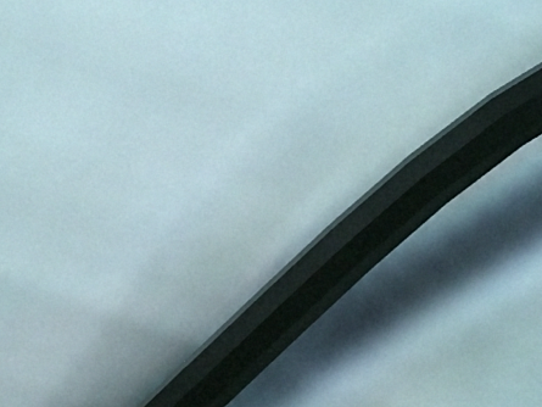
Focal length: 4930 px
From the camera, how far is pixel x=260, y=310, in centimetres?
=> About 47.8 cm
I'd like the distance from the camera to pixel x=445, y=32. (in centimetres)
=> About 49.4 cm
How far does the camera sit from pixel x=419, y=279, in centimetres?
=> About 49.0 cm
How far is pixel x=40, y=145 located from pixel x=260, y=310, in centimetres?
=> About 3.3 cm
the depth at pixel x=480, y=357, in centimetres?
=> About 48.8 cm
